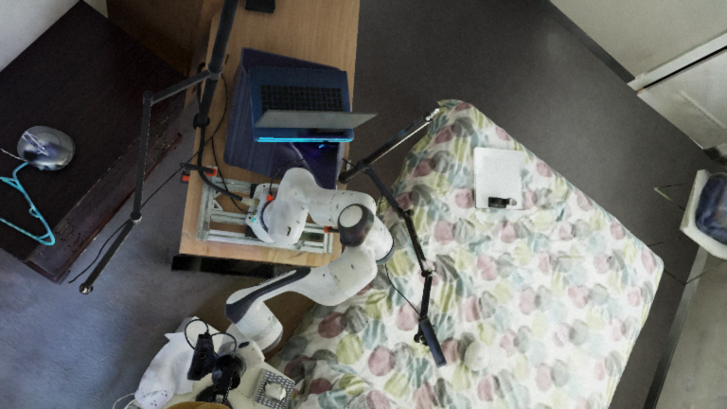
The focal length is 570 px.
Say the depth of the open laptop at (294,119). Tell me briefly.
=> It's about 1.86 metres away.
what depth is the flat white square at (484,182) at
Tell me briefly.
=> The camera is 2.92 metres from the flat white square at (484,182).
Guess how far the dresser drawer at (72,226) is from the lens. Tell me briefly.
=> About 2.13 metres from the camera.
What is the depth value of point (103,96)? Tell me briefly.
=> Somewhere near 2.05 metres.
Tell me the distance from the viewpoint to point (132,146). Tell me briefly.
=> The camera is 2.11 metres from point (132,146).
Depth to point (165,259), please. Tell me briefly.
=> 2.75 metres from the camera.
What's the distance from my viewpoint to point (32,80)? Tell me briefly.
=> About 1.98 metres from the camera.
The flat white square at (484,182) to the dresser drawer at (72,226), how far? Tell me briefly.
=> I'd say 1.90 metres.
